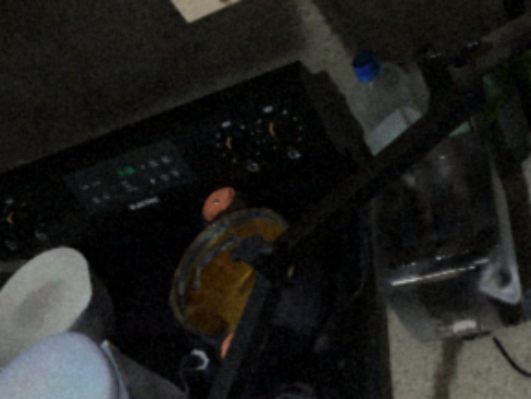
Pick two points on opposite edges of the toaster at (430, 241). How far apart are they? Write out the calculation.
True span: about 20.4 cm
Opposite edges: (376, 251), (510, 228)
Apparent span = sqrt((510 - 376)^2 + (251 - 228)^2) = 136 px
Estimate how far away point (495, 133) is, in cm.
103.0
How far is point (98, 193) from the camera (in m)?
1.14
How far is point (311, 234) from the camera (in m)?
0.52
